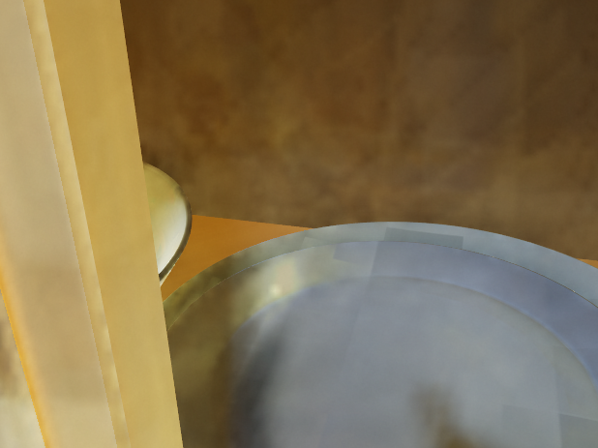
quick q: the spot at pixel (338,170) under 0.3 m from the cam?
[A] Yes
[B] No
[B]
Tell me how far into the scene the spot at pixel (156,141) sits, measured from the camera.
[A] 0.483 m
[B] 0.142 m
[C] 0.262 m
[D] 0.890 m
[A]
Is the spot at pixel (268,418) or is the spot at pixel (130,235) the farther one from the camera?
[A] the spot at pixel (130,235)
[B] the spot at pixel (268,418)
[B]
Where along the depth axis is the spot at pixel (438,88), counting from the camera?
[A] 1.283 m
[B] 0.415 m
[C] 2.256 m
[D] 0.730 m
[B]
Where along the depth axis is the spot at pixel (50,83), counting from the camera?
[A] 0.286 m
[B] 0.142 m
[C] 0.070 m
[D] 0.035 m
[C]
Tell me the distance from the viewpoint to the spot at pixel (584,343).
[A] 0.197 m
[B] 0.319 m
[B]
